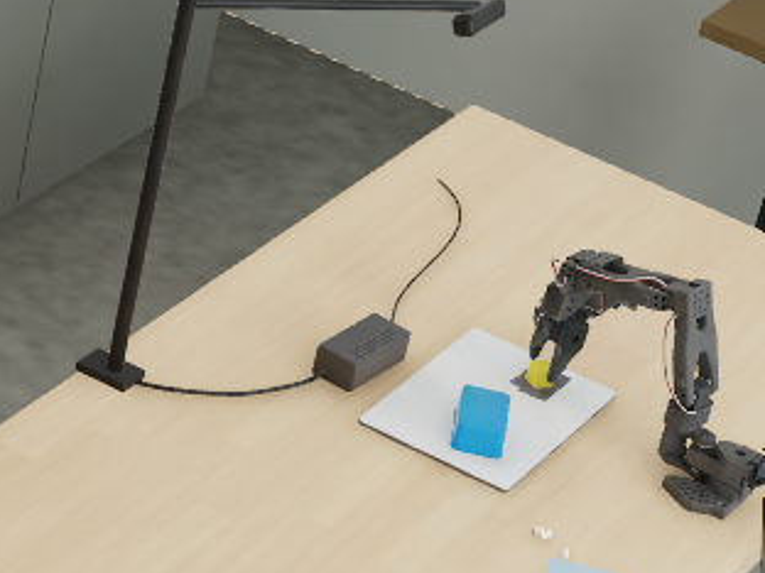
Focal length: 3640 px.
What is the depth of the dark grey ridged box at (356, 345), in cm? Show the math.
Actual size ~ 6.9 cm
Edges: (346, 328), (375, 377)
Apparent size = sqrt((375 - 346)**2 + (377 - 328)**2) = 57 px
Distance = focal length * actual size / apparent size = 3640 * 6.9 / 57 = 440.6 cm
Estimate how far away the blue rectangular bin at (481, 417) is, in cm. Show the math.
Actual size ~ 6.6 cm
Edges: (453, 416), (507, 426)
Apparent size = sqrt((507 - 453)**2 + (426 - 416)**2) = 55 px
Distance = focal length * actual size / apparent size = 3640 * 6.6 / 55 = 436.8 cm
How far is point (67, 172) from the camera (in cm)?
610.6
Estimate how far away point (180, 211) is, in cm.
617.6
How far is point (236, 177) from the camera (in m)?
6.311
